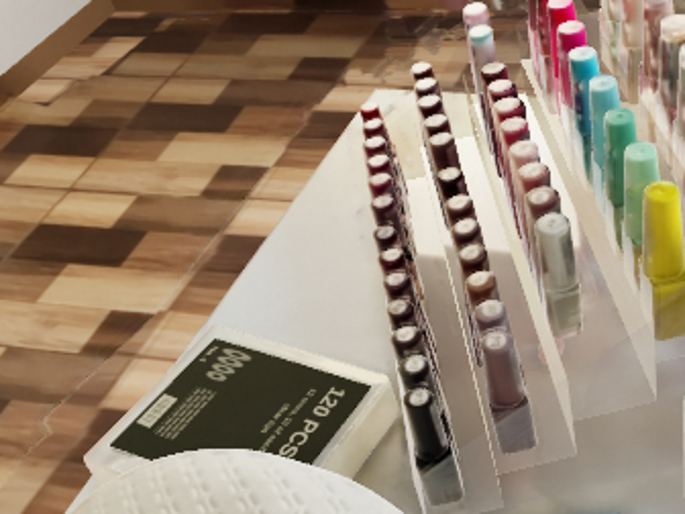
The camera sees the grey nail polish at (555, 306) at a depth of 19 inches.
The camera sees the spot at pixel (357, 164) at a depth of 30 inches.
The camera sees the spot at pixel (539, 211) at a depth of 18 inches.
